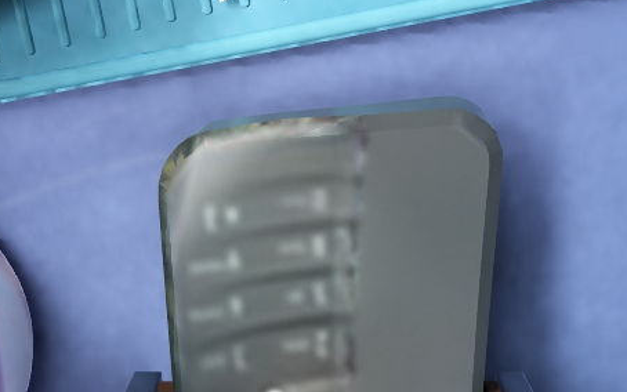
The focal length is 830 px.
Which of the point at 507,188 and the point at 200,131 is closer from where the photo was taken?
the point at 200,131

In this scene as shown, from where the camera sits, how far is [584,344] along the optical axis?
0.529ft

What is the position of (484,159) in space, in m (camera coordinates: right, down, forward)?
(0.024, -0.005, 0.116)

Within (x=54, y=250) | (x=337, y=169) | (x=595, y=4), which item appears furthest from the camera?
(x=54, y=250)

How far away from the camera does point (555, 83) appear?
0.485 ft

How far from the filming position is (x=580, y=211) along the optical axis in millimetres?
154

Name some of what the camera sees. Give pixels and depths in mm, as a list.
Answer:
- dark grey phone [283,235]: 121 mm

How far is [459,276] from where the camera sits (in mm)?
122

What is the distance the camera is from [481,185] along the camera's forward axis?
0.12m

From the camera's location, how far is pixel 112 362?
0.17 meters

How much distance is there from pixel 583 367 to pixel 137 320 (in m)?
0.09

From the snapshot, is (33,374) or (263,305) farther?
(33,374)

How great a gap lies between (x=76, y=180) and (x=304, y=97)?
0.05 meters

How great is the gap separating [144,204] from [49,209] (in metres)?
0.02

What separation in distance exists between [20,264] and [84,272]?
0.044 feet

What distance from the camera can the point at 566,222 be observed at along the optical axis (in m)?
0.15

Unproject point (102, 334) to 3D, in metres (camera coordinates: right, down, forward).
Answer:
(-0.043, 0.028, 0.169)

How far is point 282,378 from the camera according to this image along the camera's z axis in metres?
0.12
